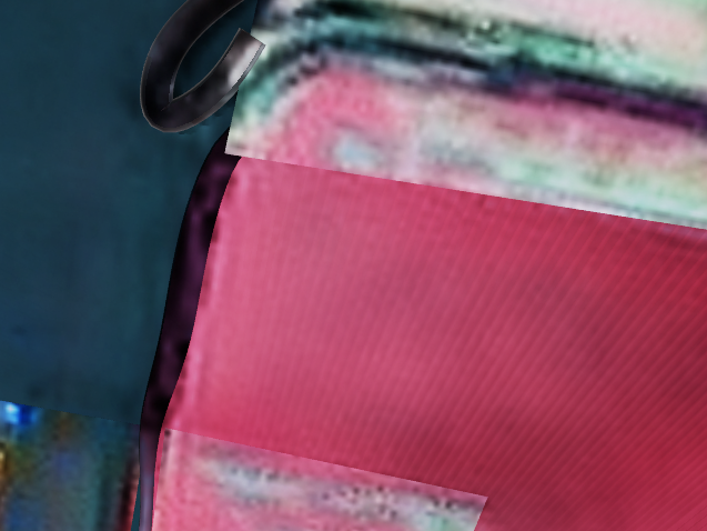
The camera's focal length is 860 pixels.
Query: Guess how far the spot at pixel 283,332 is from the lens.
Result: 21.0 cm.
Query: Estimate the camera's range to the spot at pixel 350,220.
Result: 20.4 cm.
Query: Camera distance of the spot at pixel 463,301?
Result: 20.8 cm.
